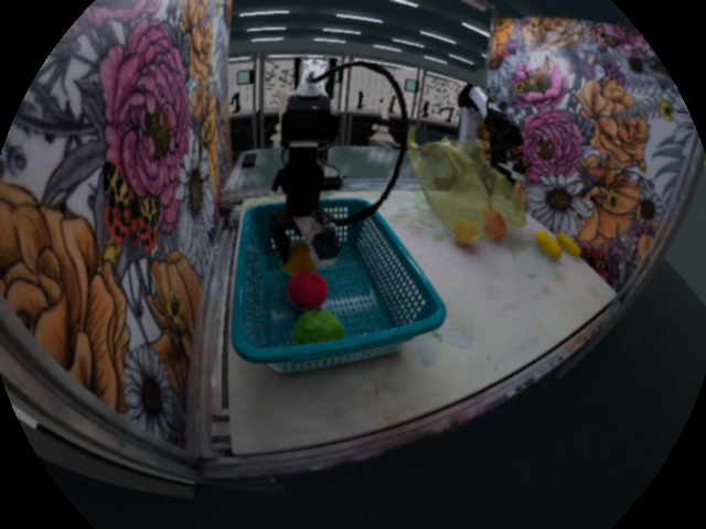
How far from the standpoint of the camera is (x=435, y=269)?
0.540 metres

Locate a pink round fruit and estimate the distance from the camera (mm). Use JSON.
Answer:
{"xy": [311, 295], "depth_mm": 380}

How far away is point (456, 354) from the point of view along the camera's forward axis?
0.371 meters

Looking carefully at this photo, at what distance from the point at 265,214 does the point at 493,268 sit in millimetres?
542

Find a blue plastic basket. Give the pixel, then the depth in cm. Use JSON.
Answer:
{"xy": [332, 352], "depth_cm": 24.8}

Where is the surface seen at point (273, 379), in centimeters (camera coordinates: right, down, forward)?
(-11.1, 15.9, 31.6)

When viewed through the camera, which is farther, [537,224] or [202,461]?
[537,224]

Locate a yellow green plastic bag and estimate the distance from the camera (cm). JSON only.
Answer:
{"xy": [456, 186], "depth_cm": 57.2}

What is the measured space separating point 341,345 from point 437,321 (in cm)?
11.9

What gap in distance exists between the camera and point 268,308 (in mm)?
408

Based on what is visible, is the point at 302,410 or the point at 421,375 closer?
the point at 302,410

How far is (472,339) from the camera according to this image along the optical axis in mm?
395

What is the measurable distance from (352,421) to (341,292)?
0.235 meters

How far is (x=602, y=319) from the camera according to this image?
468 mm

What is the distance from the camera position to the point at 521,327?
1.372 feet

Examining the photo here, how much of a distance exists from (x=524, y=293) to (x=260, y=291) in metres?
0.560

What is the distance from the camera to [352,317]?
16.29 inches

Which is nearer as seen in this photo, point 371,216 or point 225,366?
point 225,366

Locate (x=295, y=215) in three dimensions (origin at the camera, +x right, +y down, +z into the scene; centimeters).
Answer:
(-9.3, -7.9, 39.5)

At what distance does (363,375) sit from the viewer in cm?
33.6
